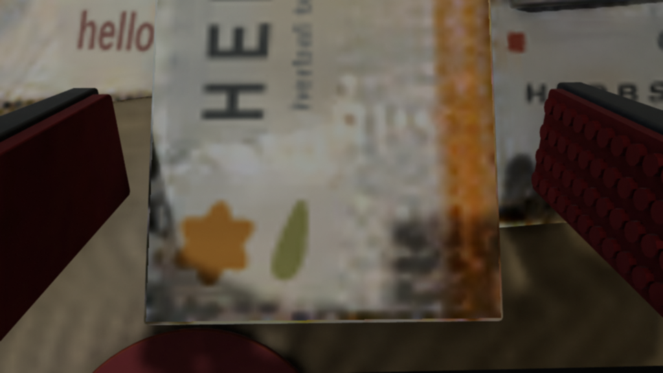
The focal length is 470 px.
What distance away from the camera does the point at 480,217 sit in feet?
0.34

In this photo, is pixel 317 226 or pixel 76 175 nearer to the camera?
pixel 76 175

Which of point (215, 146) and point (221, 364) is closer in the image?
point (215, 146)

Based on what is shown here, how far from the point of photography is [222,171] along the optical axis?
0.334 ft

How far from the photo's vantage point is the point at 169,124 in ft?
0.34

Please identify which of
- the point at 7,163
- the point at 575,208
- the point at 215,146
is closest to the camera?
the point at 7,163

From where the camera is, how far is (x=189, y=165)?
102mm

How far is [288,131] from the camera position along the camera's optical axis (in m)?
0.10

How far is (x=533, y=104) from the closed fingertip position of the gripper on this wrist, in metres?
0.08

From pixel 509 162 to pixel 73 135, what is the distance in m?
0.12

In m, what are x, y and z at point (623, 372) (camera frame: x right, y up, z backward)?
(0.016, -0.010, -0.025)

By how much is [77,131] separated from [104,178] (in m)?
0.01

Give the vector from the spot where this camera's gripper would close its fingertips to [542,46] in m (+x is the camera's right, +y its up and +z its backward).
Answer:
(0.071, 0.032, -0.048)

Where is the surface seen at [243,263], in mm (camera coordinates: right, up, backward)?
(-18, -16, -99)

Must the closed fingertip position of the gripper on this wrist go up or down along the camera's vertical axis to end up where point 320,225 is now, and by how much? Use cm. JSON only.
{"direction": "down", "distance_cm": 2.3}

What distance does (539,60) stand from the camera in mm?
156

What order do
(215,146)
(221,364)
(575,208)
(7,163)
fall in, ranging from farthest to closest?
(221,364), (215,146), (575,208), (7,163)

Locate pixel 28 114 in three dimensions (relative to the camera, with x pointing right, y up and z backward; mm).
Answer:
(-47, 11, -74)

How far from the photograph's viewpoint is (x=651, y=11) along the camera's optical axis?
0.527ft

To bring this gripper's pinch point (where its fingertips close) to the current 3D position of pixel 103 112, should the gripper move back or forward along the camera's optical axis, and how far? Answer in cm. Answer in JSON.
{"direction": "back", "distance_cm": 2.1}

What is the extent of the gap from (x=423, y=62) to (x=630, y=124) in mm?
47

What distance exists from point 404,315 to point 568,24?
12.0 centimetres

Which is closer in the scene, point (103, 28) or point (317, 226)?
point (317, 226)

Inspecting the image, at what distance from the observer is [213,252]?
0.10m

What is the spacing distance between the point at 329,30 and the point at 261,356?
98mm

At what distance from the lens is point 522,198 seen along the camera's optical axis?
152 millimetres

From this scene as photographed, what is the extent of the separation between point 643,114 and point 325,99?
0.06 metres
